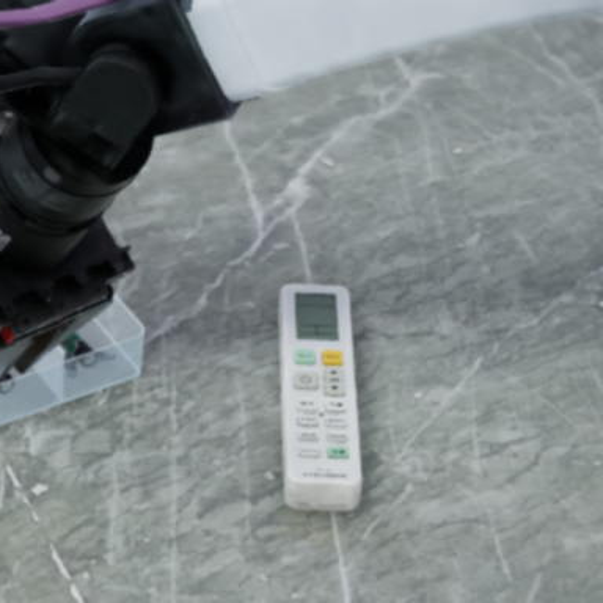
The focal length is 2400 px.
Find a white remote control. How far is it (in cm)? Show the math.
Position in the image: (305, 380)
Endpoints: (281, 398), (356, 396)
Size in pixels = √((356 - 281)² + (398 - 396)²) = 75 px
Actual size ≈ 3.7 cm
Distance = focal length × actual size / size in pixels = 2400 × 3.7 / 75 = 118.4 cm
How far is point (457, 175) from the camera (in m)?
1.360
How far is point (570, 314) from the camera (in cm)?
126.6
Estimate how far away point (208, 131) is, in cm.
138.2
